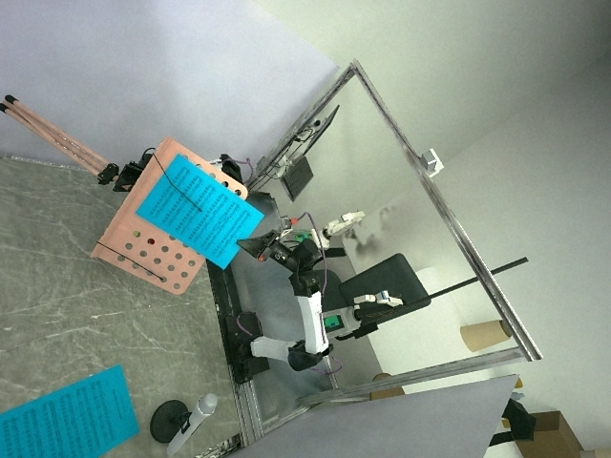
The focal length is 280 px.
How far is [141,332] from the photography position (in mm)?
974

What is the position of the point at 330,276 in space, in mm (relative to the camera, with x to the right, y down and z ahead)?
(206, 386, 2264)

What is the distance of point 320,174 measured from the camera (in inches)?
81.71

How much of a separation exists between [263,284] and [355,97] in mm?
1115

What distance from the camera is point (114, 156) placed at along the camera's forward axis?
3.856 feet

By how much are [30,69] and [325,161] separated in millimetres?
1479

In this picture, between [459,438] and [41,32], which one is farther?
[41,32]

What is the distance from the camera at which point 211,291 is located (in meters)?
1.223

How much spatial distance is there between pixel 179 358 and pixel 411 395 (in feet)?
2.652

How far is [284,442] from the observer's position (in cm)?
88.6

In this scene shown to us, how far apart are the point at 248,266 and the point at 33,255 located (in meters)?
0.797

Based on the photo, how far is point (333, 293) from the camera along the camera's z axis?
2.178 metres

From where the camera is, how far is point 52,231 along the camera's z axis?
954 mm

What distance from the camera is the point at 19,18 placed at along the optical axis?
2.324 ft

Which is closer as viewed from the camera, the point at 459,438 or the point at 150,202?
the point at 459,438

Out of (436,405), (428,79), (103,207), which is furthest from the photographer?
(428,79)

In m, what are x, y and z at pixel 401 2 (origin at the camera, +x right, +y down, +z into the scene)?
(0.387, -0.916, 1.121)

